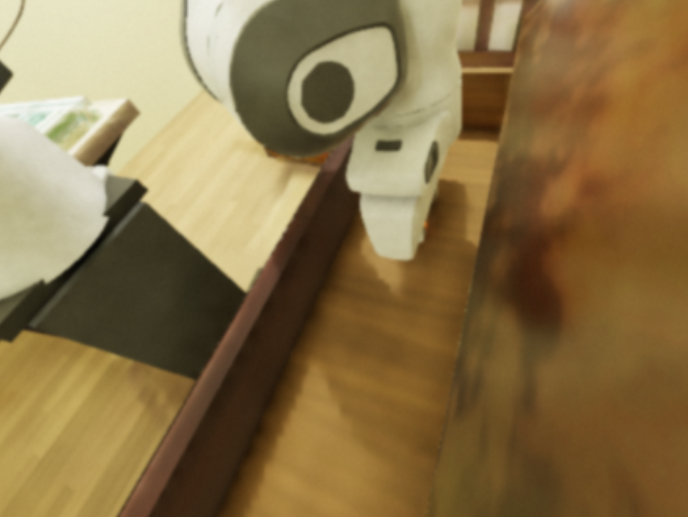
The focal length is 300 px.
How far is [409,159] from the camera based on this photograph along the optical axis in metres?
0.221

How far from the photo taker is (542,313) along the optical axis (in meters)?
0.145

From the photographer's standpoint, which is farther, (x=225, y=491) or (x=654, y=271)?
(x=225, y=491)

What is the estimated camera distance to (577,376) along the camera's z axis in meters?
0.120

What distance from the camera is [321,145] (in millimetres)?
186

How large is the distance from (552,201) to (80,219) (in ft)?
1.226

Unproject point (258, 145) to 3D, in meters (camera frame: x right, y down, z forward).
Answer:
(-0.500, -0.667, 1.752)

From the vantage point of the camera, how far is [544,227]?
170 millimetres

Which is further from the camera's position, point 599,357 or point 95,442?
point 95,442

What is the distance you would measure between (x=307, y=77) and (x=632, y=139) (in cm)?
17.3

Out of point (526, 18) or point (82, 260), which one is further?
point (526, 18)

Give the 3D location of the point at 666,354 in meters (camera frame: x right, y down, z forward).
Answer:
(0.110, 0.032, 0.101)

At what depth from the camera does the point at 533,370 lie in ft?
0.444

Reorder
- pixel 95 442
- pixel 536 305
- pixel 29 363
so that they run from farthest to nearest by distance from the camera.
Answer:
pixel 29 363, pixel 95 442, pixel 536 305

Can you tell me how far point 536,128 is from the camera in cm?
22.3

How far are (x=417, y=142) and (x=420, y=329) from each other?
0.611 ft

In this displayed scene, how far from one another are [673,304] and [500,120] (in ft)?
1.323

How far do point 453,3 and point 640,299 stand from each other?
0.190 metres

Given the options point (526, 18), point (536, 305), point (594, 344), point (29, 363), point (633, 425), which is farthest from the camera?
point (29, 363)

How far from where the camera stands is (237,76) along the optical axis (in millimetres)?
153

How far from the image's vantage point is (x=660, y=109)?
0.147m

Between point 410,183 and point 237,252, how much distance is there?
1246 mm

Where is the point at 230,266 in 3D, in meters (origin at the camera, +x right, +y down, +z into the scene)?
(-0.491, 0.029, 1.319)
